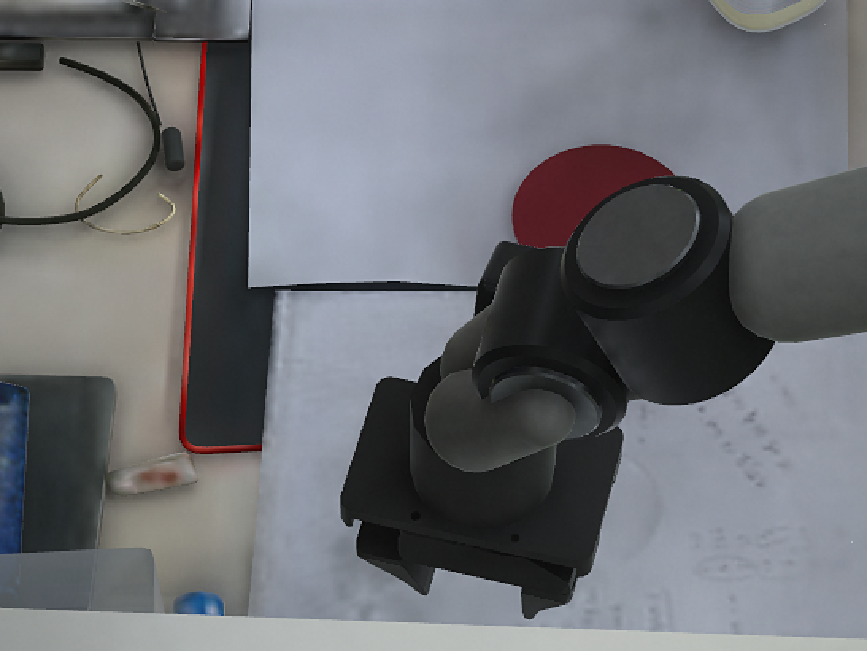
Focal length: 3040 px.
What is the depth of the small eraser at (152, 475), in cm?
140.0
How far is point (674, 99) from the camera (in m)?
1.520
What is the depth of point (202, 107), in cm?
152.7
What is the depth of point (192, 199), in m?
1.495
